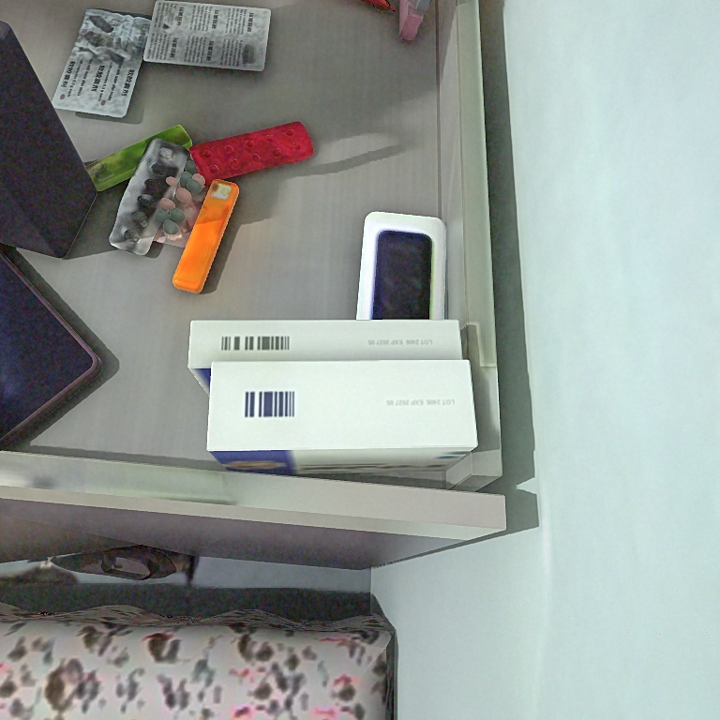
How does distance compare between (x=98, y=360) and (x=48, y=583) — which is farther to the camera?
(x=48, y=583)

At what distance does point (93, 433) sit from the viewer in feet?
1.143

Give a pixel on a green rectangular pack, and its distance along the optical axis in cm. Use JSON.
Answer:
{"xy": [123, 164], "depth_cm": 40.0}

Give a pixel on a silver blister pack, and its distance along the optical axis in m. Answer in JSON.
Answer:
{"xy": [152, 175], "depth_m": 0.399}

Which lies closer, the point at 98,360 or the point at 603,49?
the point at 603,49

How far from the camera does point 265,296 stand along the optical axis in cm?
38.5

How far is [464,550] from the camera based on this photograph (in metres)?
0.460

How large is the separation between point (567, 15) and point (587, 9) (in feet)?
0.089

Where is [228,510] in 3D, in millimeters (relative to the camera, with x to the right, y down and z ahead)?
(-67, 76, 307)

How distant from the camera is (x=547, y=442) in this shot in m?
0.301

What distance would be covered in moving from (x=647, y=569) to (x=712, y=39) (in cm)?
16.8

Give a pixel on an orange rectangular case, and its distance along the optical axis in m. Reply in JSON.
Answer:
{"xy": [202, 247], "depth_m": 0.383}

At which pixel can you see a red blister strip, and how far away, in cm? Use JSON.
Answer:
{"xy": [288, 136], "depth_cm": 42.2}

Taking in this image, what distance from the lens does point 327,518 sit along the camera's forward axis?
1.003 ft

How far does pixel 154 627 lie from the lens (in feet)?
2.608

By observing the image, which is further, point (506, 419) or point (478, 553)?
point (478, 553)

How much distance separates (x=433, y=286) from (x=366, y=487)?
143 millimetres

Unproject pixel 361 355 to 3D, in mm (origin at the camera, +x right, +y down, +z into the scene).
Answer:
(1, -2, 297)

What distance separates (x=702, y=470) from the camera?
6.94 inches

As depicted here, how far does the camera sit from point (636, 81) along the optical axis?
0.229 metres

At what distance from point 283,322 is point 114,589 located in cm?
112.5
